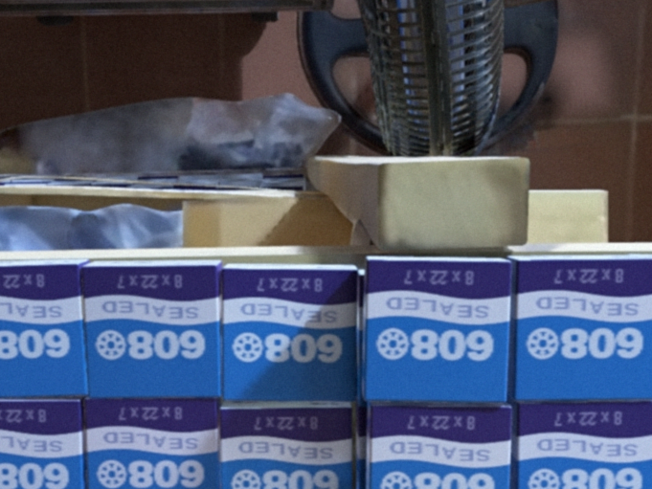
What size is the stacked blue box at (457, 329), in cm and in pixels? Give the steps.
True span ~ 3.6 cm
Edge pixels: (363, 328), (509, 331)
Apparent span = sqrt((509 - 363)**2 + (331 - 328)**2) = 146 px
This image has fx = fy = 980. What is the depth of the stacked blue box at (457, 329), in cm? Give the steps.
Distance from the camera = focal length * true span / apparent span = 980 * 3.6 / 146 = 24.2 cm
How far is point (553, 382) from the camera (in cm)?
24.3
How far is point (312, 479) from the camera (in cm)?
26.3
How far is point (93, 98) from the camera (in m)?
1.743
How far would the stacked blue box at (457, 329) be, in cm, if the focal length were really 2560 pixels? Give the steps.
Distance from the camera = focal length * true span / apparent span = 2560 * 3.6 / 146 = 63.1 cm
